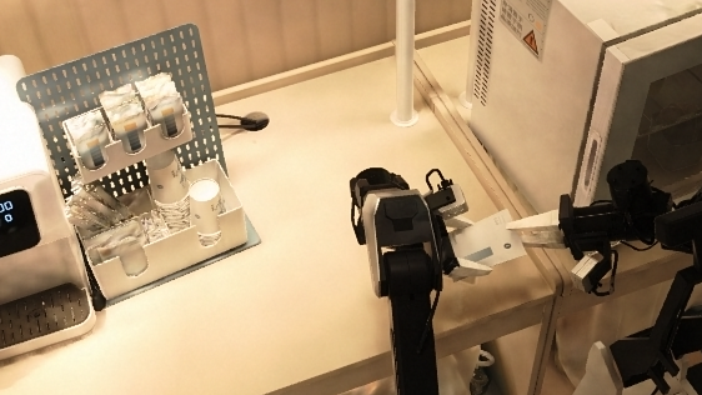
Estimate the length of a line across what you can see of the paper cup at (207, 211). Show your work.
Real size ~ 12.4 cm
Edges: (206, 179), (209, 246)
Size in the image = sqrt((209 - 206)**2 + (246 - 179)**2) = 67 px
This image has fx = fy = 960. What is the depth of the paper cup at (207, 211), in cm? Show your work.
Distance from the camera = focal length * real size / size in the image = 960 * 12.4 / 67 = 177.7 cm
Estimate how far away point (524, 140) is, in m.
1.673
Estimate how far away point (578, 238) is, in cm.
142.8
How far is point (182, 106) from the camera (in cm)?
151.2
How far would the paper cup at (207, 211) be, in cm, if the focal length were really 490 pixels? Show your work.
Distance from the camera = focal length * real size / size in the image = 490 * 12.4 / 67 = 90.7 cm
